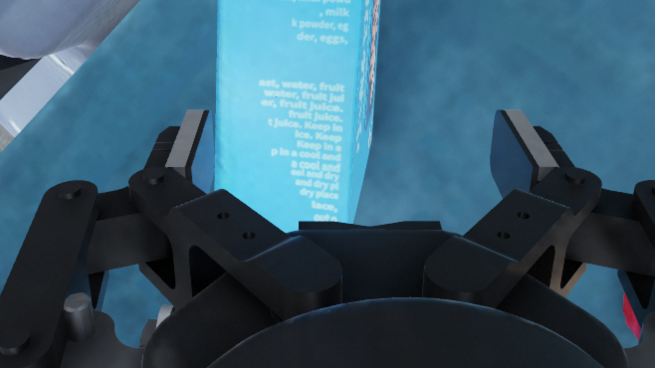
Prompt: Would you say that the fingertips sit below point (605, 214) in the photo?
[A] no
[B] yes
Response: A

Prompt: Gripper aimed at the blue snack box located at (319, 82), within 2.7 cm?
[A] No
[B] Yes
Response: B

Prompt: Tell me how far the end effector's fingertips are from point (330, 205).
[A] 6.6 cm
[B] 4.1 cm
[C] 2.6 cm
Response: A

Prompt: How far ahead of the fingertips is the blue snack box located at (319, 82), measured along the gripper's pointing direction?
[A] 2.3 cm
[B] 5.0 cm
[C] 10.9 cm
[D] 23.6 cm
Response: B

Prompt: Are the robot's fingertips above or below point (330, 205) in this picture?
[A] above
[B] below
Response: A

